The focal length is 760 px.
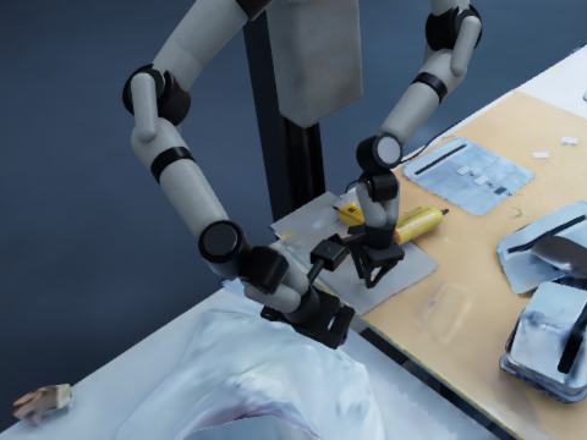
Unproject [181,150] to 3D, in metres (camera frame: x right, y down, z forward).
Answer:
(-0.162, -0.100, 1.092)

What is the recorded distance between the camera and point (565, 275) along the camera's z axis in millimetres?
1357

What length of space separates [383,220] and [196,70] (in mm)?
411

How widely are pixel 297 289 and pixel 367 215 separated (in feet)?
0.996

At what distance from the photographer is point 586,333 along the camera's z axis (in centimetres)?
115.8

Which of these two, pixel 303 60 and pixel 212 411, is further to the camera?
pixel 303 60

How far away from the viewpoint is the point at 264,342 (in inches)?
54.33

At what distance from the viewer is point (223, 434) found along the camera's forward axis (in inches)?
46.69

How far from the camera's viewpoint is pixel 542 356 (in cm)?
117.9

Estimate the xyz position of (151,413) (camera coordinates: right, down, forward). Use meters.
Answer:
(-0.246, 0.334, 1.301)

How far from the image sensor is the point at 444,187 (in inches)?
64.15

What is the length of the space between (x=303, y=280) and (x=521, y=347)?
39.4cm

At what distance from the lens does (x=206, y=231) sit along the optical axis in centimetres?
102.2

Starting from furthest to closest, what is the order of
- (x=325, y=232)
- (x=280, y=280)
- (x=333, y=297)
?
1. (x=325, y=232)
2. (x=333, y=297)
3. (x=280, y=280)

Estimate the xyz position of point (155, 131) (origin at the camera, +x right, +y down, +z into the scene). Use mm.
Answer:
(-200, -129, 1095)

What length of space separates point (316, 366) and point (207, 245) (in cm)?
36.4

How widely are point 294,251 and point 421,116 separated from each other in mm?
394

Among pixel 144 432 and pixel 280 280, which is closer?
pixel 280 280

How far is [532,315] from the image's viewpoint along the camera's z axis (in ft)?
3.953

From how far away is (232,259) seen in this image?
1.002m

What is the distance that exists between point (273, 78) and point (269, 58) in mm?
47

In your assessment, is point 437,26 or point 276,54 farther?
point 276,54

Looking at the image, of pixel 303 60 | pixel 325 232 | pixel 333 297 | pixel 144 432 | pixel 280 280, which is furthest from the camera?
pixel 325 232
